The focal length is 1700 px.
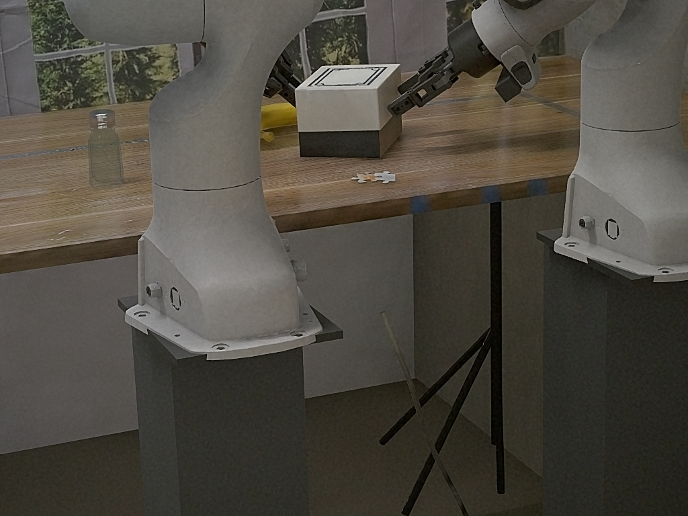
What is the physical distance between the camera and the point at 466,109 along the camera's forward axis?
2.626 m

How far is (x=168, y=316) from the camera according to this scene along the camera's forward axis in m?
1.697

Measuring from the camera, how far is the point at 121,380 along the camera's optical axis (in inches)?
143.15

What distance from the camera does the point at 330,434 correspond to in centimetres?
362.2

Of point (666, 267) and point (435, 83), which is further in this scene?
point (435, 83)

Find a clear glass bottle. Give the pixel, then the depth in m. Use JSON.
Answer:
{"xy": [101, 164], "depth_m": 2.216}

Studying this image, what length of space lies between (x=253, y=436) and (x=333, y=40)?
1.258 meters

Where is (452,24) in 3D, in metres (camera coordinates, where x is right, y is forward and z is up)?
(0.189, 2.959, 0.406)

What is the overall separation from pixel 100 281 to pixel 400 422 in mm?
691

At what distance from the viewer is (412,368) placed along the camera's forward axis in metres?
3.906

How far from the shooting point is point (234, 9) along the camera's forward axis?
5.322 ft

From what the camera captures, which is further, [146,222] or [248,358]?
[146,222]

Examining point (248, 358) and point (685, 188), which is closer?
point (248, 358)

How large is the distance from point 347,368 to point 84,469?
0.672 m

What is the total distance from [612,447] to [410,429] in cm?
172.1

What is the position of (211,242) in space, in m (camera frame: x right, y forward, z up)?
(-0.128, 1.655, 0.015)

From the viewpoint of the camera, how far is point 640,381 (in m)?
1.917

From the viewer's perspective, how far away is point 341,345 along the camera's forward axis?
3818mm
